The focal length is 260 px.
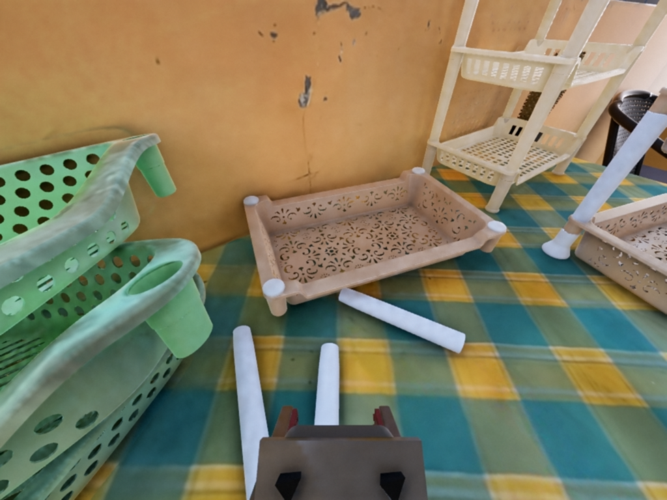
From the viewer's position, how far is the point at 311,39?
27.6 centimetres

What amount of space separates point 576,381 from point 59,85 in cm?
47.6

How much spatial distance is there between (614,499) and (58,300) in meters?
0.41

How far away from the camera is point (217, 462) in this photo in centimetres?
17.5

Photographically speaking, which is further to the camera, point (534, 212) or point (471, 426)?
point (534, 212)

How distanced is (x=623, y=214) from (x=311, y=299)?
0.41 metres

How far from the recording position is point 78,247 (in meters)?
0.14

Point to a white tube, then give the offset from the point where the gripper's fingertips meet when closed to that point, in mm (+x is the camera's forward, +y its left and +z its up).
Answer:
(329, 380), offset (73, 4, -16)

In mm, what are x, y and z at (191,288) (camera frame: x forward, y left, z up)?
(135, 75, -20)

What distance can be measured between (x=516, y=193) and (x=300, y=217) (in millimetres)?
379

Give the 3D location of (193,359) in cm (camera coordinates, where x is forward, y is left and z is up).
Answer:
(22.8, 12.5, -9.7)

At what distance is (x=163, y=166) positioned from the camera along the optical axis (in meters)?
0.21

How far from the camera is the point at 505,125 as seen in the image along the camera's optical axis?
0.54 m

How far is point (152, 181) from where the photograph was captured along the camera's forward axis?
20.2 cm

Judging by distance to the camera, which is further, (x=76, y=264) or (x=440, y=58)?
(x=440, y=58)

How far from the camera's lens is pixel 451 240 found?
0.35m

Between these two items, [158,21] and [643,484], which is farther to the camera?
[158,21]

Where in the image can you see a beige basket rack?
(606, 247)

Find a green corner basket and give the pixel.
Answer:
(99,379)

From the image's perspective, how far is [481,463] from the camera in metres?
0.17
